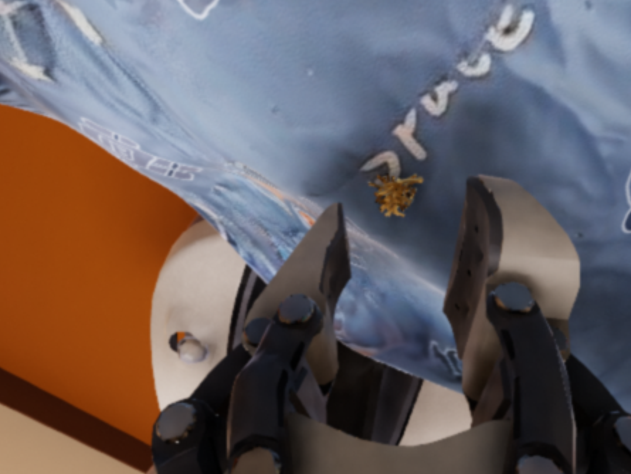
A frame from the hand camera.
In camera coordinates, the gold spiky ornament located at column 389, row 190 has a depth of 0.146 m.
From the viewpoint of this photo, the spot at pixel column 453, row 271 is 0.123 m away.
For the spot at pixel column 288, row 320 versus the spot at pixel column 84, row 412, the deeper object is the spot at pixel column 84, row 412.
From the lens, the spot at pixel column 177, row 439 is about 0.079 m away.
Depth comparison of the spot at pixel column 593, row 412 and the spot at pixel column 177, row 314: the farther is the spot at pixel column 177, row 314.
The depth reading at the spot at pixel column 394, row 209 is 0.152 m.
